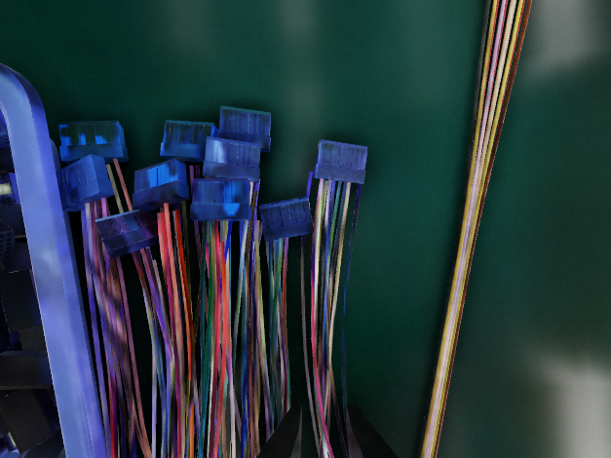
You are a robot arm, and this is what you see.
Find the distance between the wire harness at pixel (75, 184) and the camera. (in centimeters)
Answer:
10.5 centimeters
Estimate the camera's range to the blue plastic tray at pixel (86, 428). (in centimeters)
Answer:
9.7 centimeters
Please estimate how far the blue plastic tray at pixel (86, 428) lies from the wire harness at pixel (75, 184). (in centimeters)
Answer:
8.8 centimeters
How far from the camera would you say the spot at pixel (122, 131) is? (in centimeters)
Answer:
11.5 centimeters
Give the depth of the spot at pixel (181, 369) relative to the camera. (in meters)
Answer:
0.106 meters
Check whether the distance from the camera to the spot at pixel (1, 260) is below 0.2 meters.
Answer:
yep
